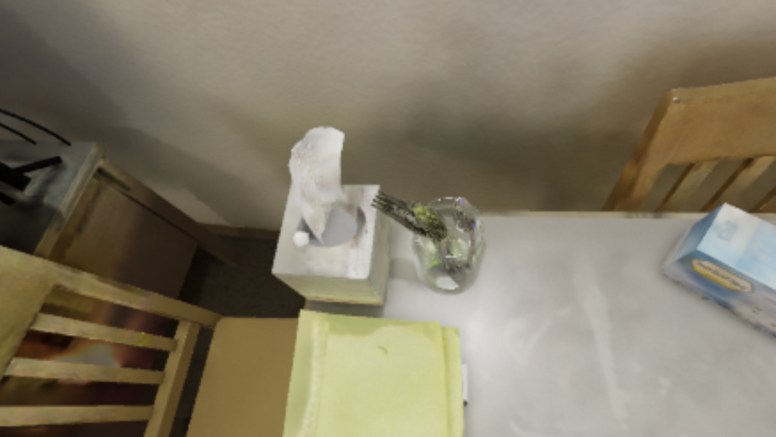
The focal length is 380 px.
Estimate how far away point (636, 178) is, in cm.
49.1
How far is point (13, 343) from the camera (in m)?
0.526
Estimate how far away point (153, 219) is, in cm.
102.2
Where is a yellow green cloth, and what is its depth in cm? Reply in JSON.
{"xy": [363, 407], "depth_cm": 42.9}
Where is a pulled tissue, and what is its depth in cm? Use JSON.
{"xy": [320, 173], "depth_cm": 40.2}
